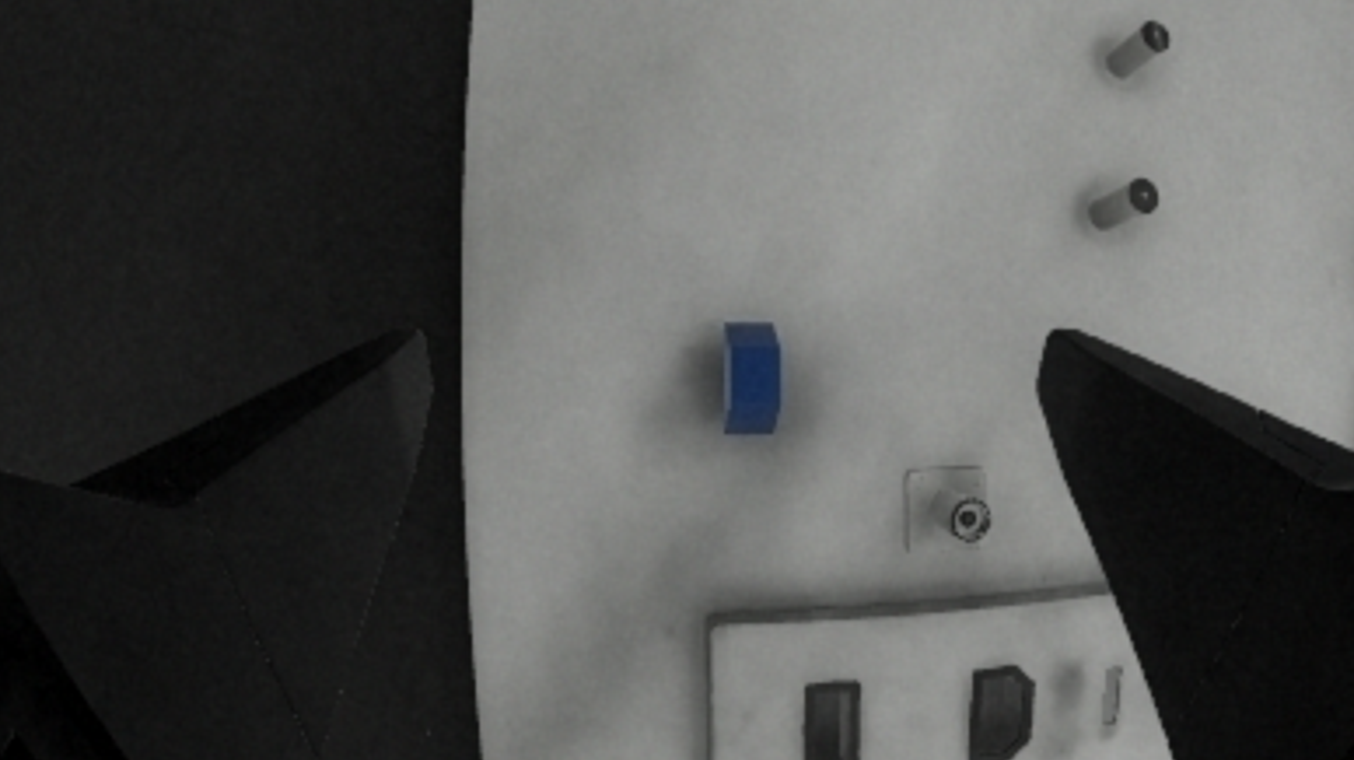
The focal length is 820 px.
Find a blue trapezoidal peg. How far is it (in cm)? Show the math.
Pixel: (743, 369)
Opposite edges: (752, 322), (752, 433)
Size in pixels = 433 - 322 = 111 px
Physical size ≈ 2.0 cm
Depth = focal length · physical size / size in pixels = 820 · 2.0 / 111 = 14.8 cm
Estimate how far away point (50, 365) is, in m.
0.17
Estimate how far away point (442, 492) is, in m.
0.17
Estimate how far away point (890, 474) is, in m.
0.17
